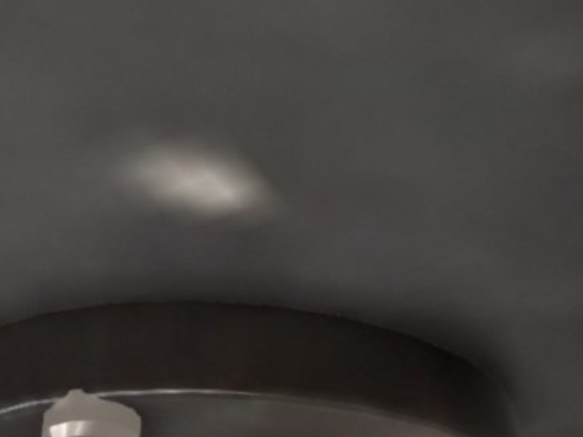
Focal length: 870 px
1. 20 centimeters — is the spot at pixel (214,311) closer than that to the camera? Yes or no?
Yes
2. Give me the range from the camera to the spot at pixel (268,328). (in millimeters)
83
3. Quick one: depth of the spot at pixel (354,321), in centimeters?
8.7
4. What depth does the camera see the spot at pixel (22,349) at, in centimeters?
8.2
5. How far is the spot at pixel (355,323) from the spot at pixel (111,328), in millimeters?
24
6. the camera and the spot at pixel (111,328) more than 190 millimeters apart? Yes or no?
No
